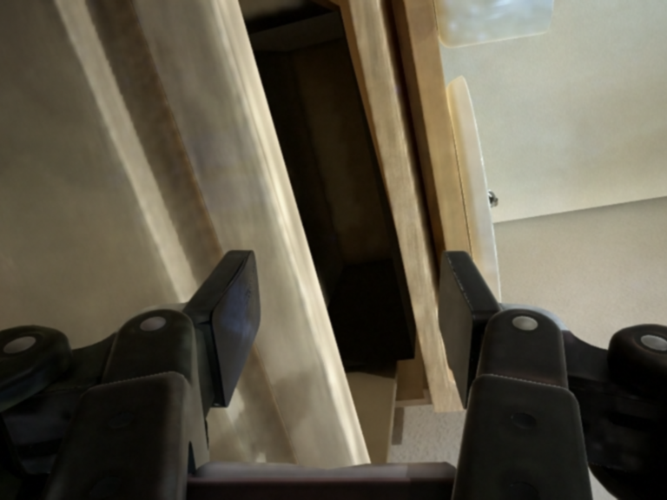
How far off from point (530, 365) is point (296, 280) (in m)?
0.100

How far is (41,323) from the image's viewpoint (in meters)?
0.184

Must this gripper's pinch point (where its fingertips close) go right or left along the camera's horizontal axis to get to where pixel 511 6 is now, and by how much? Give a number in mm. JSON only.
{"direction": "right", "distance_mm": 148}

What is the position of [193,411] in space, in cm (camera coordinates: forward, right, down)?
(6.2, -1.8, 2.1)

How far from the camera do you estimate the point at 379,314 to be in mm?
509

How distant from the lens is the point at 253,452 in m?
0.195

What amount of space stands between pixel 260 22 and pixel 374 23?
0.125 metres

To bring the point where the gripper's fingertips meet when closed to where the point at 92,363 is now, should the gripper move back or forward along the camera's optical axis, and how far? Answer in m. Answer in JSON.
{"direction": "back", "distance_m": 0.047}

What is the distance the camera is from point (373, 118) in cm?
31.7

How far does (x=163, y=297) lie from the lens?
0.168 meters

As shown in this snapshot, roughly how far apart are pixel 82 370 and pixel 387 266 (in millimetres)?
559

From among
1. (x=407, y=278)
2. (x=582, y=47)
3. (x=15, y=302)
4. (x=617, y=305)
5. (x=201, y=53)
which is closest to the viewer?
(x=201, y=53)

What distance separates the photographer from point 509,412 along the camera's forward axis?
4.7cm

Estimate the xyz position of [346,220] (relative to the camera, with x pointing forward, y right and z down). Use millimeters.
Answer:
(638, 20, -41)

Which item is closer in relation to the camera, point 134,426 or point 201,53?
point 134,426

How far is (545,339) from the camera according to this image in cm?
6.9

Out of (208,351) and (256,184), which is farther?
(256,184)

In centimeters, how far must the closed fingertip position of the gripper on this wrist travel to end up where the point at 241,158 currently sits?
5.0

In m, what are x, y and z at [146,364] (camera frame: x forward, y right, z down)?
(0.068, -0.027, 0.016)

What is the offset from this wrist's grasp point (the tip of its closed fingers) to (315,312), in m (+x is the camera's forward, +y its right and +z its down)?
(0.040, -0.011, 0.015)

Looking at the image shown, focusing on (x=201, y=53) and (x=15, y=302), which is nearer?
(x=201, y=53)

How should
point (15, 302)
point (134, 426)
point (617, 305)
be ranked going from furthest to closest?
point (617, 305) > point (15, 302) > point (134, 426)

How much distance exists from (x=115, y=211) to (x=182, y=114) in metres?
0.043

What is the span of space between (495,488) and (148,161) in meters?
0.146

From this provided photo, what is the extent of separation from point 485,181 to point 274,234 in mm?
268

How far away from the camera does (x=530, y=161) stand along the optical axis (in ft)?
3.313

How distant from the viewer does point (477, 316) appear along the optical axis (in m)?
0.084
